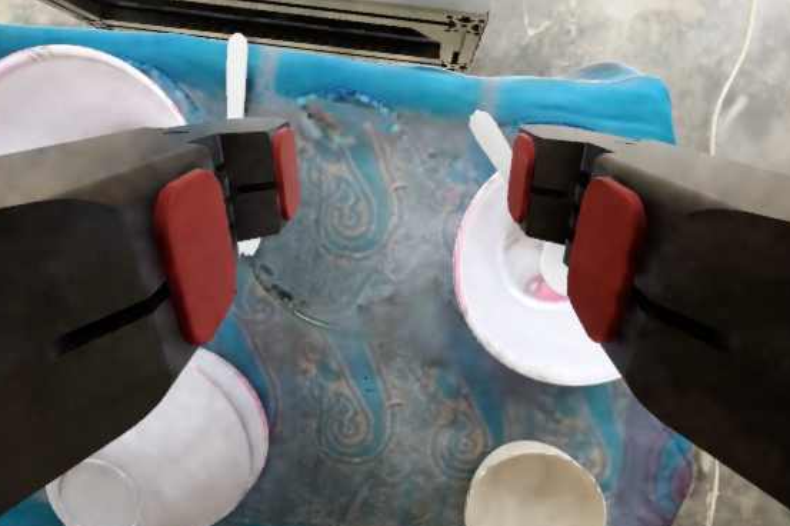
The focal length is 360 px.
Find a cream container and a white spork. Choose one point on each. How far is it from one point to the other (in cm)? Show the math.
Cream container: pixel (509, 495), depth ≈ 29.2 cm
White spork: pixel (236, 96), depth ≈ 25.4 cm
Offset across the image ≈ 36.9 cm
Depth offset = 29.2 - 25.4 = 3.8 cm
Distance = √(offset across the image² + depth offset²) = √(36.9² + 3.8²) = 37.1 cm
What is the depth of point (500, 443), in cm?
29.7
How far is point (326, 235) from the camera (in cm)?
27.7
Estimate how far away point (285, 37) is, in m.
0.46
